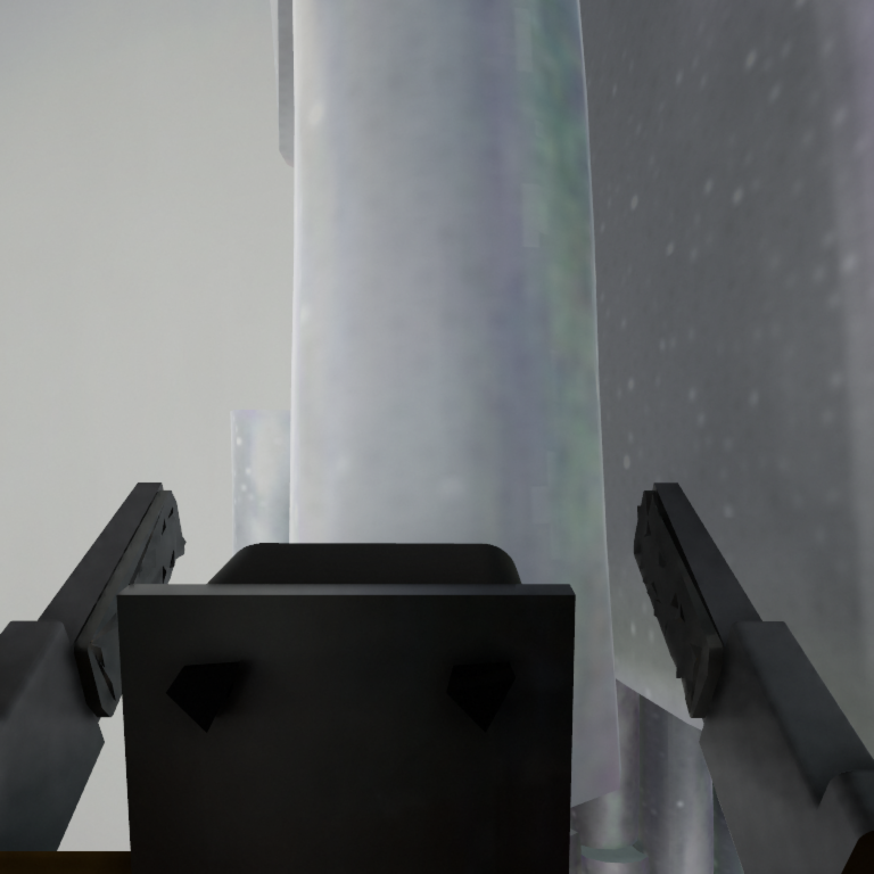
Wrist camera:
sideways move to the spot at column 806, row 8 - Right: 7.1 centimeters
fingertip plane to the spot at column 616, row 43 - 12.6 centimeters
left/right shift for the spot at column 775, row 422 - Right: 6.7 centimeters
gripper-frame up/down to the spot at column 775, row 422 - Up: 1.7 centimeters
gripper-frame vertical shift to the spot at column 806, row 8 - Up: 8.2 centimeters
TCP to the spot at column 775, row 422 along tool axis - 0.7 centimeters
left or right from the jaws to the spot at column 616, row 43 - Right
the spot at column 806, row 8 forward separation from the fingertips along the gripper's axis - 4.0 centimeters
